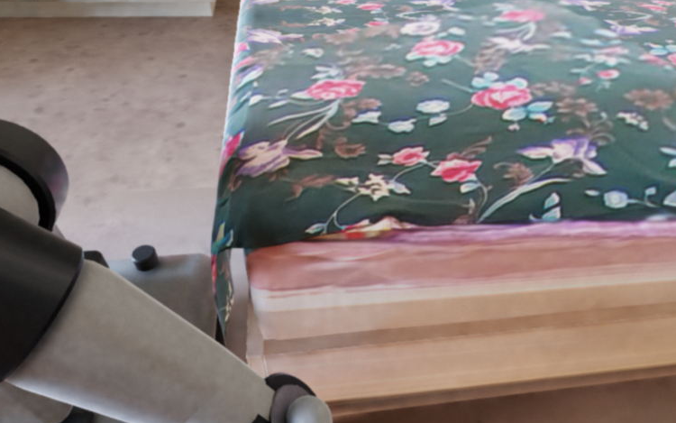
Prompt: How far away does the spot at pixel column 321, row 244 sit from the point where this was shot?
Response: about 17.1 in

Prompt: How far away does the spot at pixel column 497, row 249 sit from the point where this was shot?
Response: about 18.4 in

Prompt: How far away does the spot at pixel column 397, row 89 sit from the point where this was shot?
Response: about 25.3 in

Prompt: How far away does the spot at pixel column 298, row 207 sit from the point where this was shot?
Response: about 17.5 in

